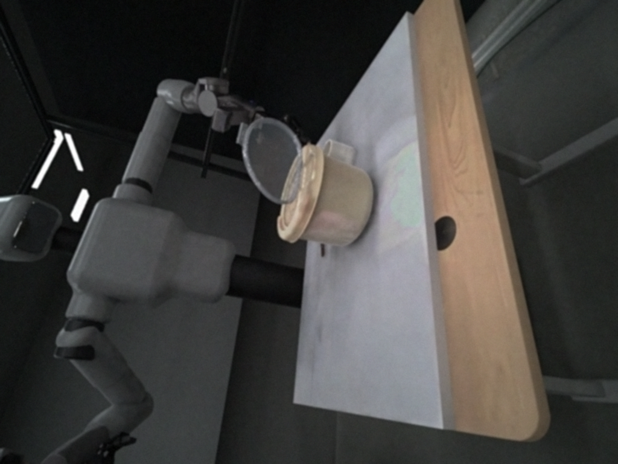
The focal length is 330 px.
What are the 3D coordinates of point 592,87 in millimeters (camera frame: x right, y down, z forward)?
(834, -424, 967)

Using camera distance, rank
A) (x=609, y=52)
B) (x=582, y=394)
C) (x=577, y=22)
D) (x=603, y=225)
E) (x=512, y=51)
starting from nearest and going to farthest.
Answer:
1. (x=582, y=394)
2. (x=603, y=225)
3. (x=609, y=52)
4. (x=577, y=22)
5. (x=512, y=51)

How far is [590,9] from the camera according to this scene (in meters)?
1.029

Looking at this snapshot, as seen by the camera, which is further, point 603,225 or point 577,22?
point 577,22

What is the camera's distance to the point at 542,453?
873 millimetres

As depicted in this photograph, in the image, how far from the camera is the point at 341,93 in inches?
79.23

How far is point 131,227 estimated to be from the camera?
2.816 feet

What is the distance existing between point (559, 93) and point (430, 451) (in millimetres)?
1319

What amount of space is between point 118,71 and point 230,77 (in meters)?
0.646

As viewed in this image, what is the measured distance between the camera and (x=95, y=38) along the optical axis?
5.677ft

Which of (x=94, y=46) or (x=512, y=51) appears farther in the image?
(x=94, y=46)

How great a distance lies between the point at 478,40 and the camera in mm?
1497

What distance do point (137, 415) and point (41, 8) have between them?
1918 millimetres

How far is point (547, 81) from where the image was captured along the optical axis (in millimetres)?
1113

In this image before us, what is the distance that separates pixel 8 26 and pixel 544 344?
2478mm

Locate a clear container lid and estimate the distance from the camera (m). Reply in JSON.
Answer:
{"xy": [273, 166], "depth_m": 0.568}

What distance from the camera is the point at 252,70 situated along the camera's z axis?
1883mm

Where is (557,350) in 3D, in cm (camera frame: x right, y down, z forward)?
(67.5, 32.1, 89.5)
